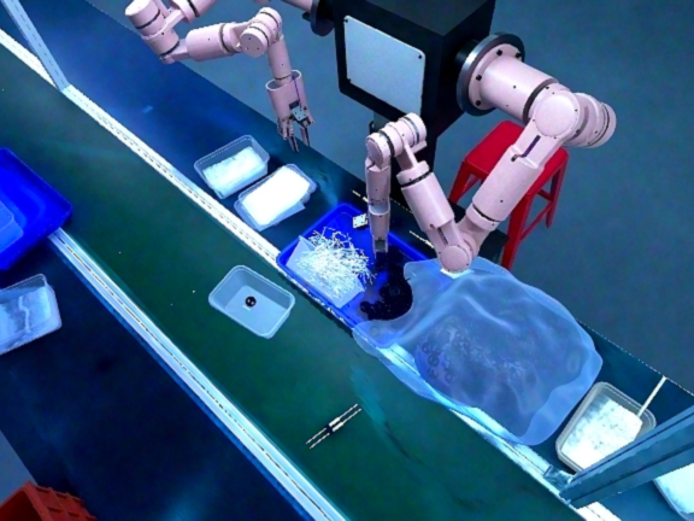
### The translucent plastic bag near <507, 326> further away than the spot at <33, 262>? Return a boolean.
false

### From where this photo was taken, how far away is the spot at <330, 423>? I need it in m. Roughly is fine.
approximately 1.1 metres

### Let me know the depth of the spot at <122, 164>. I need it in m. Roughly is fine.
approximately 1.6 metres

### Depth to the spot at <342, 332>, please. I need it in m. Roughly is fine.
approximately 1.2 metres

